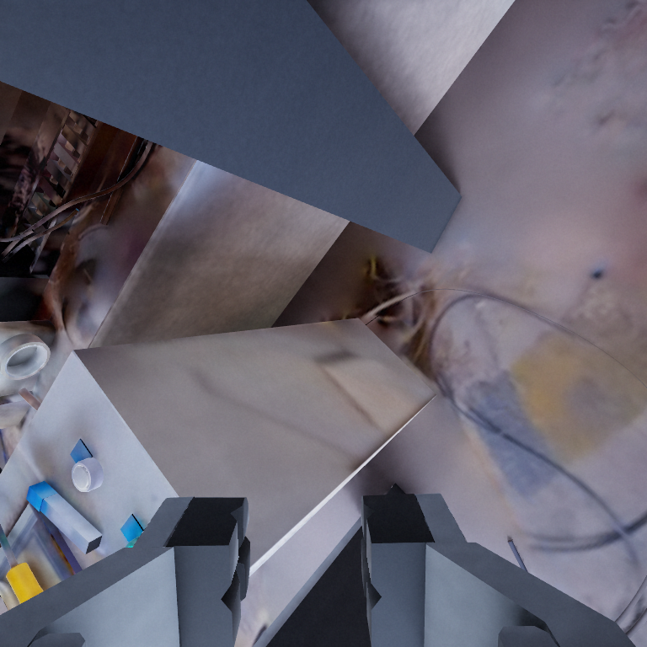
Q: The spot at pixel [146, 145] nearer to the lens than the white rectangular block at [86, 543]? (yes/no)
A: No
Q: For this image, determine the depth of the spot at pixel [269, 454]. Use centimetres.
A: 48.5 centimetres
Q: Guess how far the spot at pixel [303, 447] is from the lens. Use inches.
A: 21.0 inches
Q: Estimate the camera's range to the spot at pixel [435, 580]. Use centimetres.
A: 6.5 centimetres
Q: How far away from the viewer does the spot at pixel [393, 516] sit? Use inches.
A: 2.9 inches
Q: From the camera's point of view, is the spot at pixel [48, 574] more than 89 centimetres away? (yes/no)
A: No
